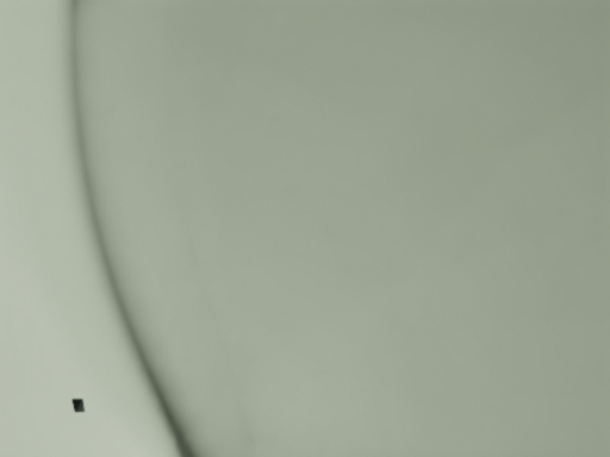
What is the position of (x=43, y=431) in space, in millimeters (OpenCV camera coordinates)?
(-37, 29, 80)

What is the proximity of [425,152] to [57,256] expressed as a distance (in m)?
0.081

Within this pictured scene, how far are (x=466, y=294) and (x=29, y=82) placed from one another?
4.04 inches

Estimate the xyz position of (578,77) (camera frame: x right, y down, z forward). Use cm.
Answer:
(4.0, -2.2, 8.3)

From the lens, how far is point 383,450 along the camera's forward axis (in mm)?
89

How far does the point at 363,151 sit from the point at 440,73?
19mm

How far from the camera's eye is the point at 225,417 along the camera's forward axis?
5.33 inches

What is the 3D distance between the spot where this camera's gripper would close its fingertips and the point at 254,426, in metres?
0.019

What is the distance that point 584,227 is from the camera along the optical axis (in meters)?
0.073

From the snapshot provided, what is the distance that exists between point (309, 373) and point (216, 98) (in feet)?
0.209

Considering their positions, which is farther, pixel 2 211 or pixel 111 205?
pixel 111 205

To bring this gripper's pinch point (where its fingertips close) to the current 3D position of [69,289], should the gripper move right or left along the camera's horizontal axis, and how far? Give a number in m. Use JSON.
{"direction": "left", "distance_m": 0.041}

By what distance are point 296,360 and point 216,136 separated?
0.172 feet

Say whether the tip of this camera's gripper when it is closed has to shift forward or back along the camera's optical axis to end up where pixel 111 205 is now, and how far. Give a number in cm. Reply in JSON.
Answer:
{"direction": "forward", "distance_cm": 2.2}

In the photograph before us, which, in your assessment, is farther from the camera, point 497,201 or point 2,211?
point 2,211

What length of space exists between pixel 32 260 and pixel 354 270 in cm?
6.6

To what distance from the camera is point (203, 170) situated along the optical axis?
0.423ft

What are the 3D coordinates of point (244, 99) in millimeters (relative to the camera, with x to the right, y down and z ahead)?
(-13, -28, 124)

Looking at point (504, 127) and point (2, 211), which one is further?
point (2, 211)

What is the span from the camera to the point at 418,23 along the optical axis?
10.4 centimetres

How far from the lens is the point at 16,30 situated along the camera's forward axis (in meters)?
0.122

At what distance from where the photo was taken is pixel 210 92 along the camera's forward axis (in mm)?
128

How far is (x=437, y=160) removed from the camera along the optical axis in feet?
0.313

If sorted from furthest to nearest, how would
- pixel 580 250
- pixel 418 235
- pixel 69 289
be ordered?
pixel 69 289, pixel 418 235, pixel 580 250

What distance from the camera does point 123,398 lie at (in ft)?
0.414

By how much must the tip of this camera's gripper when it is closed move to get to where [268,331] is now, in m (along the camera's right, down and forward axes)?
(0.002, -0.016, 0.009)

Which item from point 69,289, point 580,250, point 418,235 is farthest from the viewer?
point 69,289
